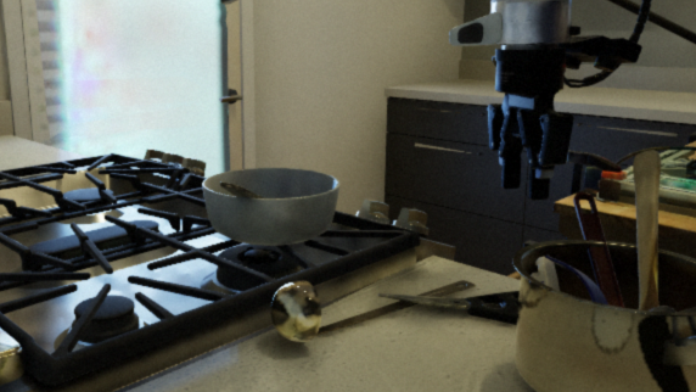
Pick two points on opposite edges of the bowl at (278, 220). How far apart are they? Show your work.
True span ≈ 16.2 cm
Edges: (205, 206), (335, 206)
Span in pixels = 335 - 205 = 130 px
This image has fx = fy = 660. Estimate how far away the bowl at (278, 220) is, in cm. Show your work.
Depth = focal length · true span / span in pixels = 660 · 16.2 / 130 = 82.2 cm
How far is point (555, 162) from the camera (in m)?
0.74
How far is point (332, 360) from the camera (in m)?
0.63
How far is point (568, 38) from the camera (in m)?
0.74
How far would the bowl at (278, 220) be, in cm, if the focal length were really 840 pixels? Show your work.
Depth = focal length · true span / span in pixels = 840 · 16.2 / 130 = 104.7 cm
